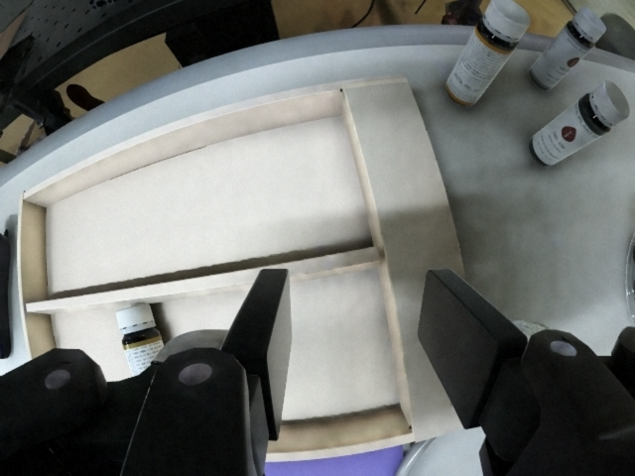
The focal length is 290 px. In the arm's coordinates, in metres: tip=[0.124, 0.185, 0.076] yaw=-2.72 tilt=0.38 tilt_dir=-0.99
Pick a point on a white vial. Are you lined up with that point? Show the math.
White vial: at (560, 55)
Spot straight below the gripper: (346, 291)
Offset right in the picture ≈ 0.152 m
Offset up in the picture ≈ 0.148 m
Picture right, in the arm's axes = (cos(yaw), sin(yaw)) = (cos(-2.72), sin(-2.72)) = (-0.912, -0.409)
Picture up, in the arm's axes = (-sin(yaw), cos(yaw)) = (0.409, -0.912)
Move = offset right · picture right + offset up · picture up = 0.152 · (-0.912, -0.409) + 0.148 · (0.409, -0.912) = (-0.078, -0.197) m
New position = tip + move = (0.124, 0.185) + (-0.078, -0.197) = (0.046, -0.012) m
Distance to move = √((-0.078)² + (-0.197)²) = 0.212 m
Lined up (within 0.02 m)? 0.212 ≥ 0.02, so no
